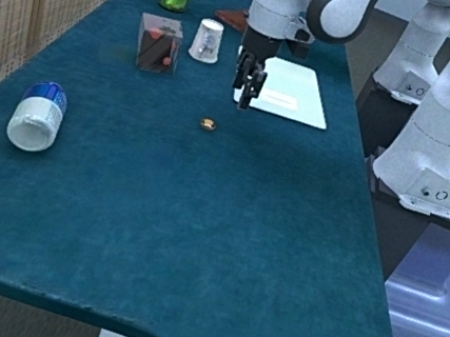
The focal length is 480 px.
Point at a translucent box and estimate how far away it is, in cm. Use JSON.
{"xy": [152, 57], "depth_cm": 102.7}
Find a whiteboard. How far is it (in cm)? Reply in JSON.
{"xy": [297, 83], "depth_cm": 124.8}
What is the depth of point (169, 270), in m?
0.642
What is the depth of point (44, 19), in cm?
164.5
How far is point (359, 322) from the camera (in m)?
0.683
